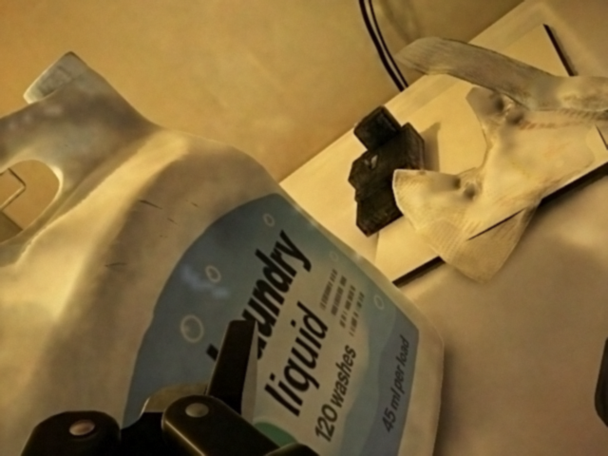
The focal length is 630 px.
(1) the black block at pixel (401, 143) vs the surface at (44, 65), which is further away
Solution: the surface at (44, 65)
(2) Tell me the distance from the viewpoint to the crumpled cloth at pixel (553, 117). (Unit: cm)
Solution: 44.9 centimetres
(3) Compute the norm of the vector from the black block at pixel (401, 143) to the crumpled cloth at pixel (553, 117). (Unit: cm)
Solution: 14.8 centimetres
(4) How far is the surface at (456, 204) from me, looking through this camera? (Unit: cm)
Solution: 45.0 centimetres
(5) The surface at (44, 65) to the surface at (252, 174), how far? (Unit: cm)
Solution: 78.6 centimetres
(6) I need the actual distance from the surface at (299, 33) to the surface at (329, 370), not the on-screen one. (Unit: cm)
Solution: 69.9 centimetres
